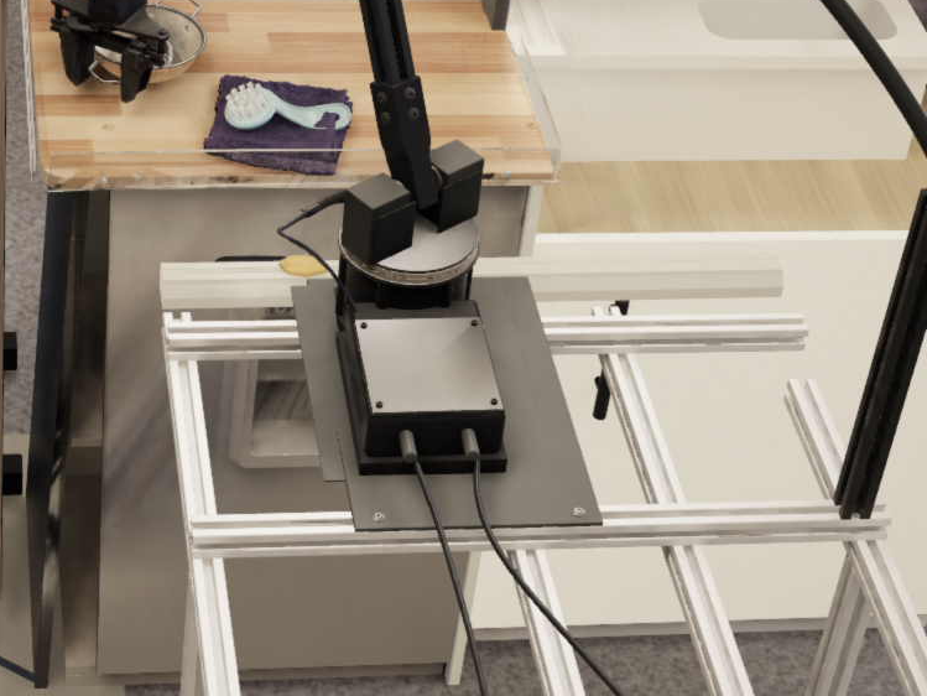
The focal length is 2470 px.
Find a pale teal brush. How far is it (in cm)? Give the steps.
Position in the image: (256, 112)
Endpoints: (226, 105), (347, 106)
Span in pixels = √((347 - 226)² + (106 - 105)²) = 121 px
Physical span ≈ 9.8 cm
Distance from the camera = focal length × physical span / span in pixels = 2470 × 9.8 / 121 = 200.0 cm
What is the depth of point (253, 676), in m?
2.27
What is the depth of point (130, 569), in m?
2.15
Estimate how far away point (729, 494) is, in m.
2.24
